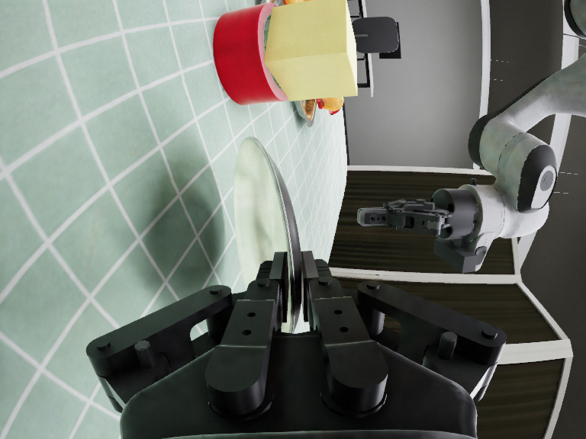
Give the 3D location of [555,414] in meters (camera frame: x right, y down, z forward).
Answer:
(0.784, 0.586, 0.462)

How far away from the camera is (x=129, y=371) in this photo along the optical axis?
6.8cm

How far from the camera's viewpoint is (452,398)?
1.92 inches

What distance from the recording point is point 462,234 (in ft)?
1.200

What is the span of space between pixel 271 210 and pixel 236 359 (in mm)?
132

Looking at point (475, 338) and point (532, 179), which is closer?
point (475, 338)

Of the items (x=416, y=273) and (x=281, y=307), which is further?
(x=416, y=273)

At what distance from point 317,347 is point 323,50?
20.8 centimetres

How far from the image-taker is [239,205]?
241mm

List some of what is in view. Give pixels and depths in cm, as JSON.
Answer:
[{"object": "yellow cube", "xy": [306, 49], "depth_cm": 20.2}, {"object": "red tape roll", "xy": [250, 72], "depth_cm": 21.7}]

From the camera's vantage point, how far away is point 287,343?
7.6cm

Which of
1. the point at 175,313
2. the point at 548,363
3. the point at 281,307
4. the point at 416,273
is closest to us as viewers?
the point at 175,313

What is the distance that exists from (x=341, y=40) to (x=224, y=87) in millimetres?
109

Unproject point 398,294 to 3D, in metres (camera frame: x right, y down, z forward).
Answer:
(0.038, 0.027, 0.098)

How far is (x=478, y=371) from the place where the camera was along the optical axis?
0.204 feet

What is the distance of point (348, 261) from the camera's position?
1.213 m

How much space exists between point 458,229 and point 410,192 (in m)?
0.969

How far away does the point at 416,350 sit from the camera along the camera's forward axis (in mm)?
83
